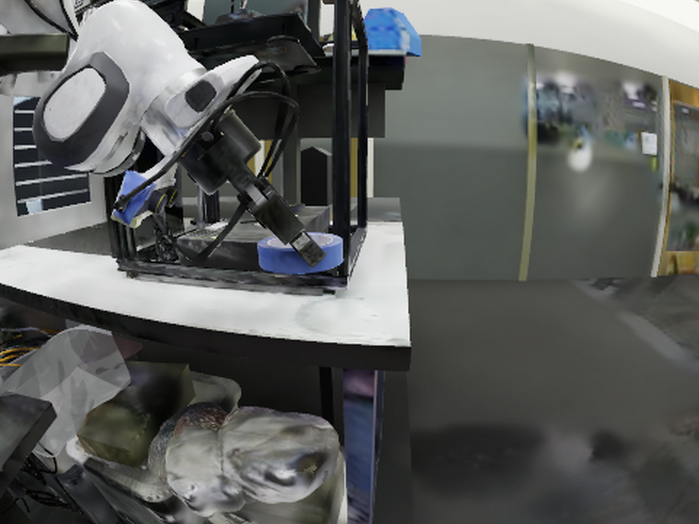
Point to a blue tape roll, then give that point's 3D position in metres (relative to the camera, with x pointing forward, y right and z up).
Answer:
[275,254], at (0.373, -0.080, 0.007)

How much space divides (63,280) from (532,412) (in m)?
1.728

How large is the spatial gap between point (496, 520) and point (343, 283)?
3.338 ft

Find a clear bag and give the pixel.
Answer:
(79,381)

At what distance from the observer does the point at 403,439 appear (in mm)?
1296

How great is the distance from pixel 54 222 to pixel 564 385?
81.36 inches

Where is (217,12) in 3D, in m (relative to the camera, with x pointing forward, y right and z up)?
(0.965, -0.487, 0.879)

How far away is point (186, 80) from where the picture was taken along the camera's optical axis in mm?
260

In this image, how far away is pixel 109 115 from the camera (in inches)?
9.35

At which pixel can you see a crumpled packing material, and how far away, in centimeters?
(276, 462), 46.6 centimeters

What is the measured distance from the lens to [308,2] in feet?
3.120

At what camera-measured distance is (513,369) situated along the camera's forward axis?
1713 mm

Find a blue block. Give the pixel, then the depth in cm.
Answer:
[391, 32], 75.4 cm

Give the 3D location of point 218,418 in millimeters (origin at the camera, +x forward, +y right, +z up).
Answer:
(596, -249, -303)

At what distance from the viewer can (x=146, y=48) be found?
23.5 centimetres

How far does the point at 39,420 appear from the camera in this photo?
12.09 inches

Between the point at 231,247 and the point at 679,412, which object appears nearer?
the point at 231,247

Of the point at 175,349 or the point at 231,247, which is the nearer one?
the point at 231,247

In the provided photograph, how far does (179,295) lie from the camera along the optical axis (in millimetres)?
475

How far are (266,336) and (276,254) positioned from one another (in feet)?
0.296

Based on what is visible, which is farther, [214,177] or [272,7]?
[272,7]
